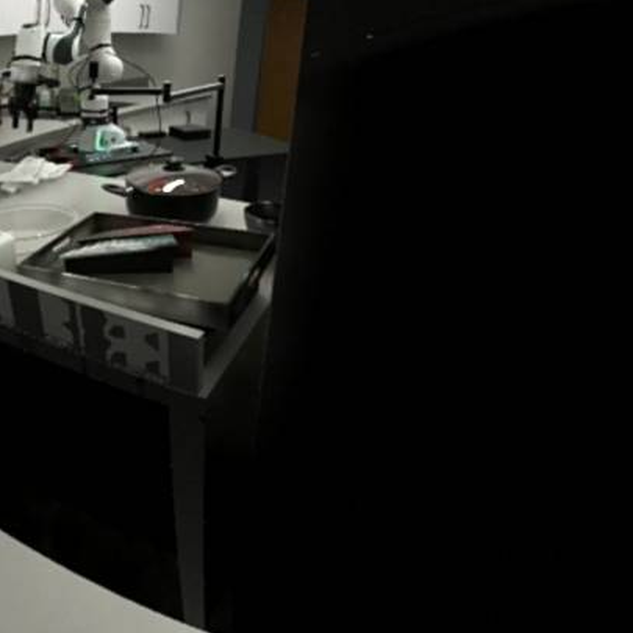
| dist point <429, 411> to the white towel located at <33, 171> (cm) | 136 |
| farther item, the white towel located at <33, 171> vs point <388, 66> | white towel located at <33, 171> |
| point <547, 164> distance from lens (cm) | 41 |
| point <44, 399>–point <547, 164> distance (cm) | 112 |
| depth of point <44, 399> (cm) | 102 |
